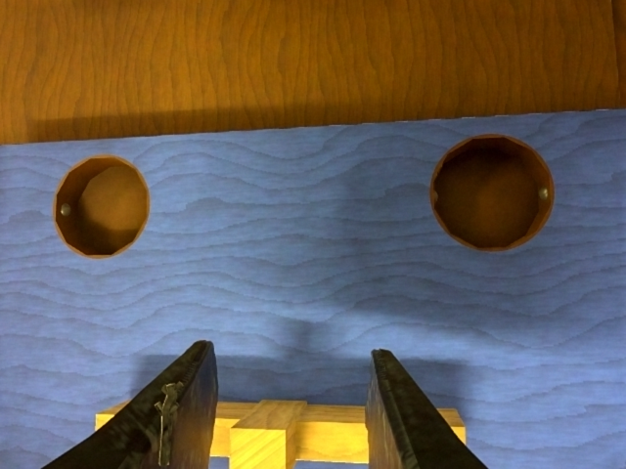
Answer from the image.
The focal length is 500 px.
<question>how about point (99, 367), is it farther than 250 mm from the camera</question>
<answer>no</answer>
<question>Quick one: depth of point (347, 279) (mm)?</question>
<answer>151</answer>
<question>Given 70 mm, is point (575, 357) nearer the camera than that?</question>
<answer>no</answer>
